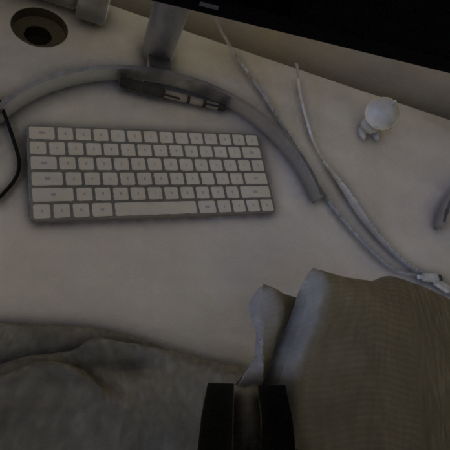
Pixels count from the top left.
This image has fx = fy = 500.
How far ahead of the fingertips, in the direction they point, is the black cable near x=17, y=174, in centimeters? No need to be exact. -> Looks like 38 cm.
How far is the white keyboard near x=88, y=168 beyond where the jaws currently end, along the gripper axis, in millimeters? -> About 410 mm, forward only.
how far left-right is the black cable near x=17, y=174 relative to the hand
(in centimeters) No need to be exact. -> Should be 23 cm left.
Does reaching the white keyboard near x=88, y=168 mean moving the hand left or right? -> Easy: left.
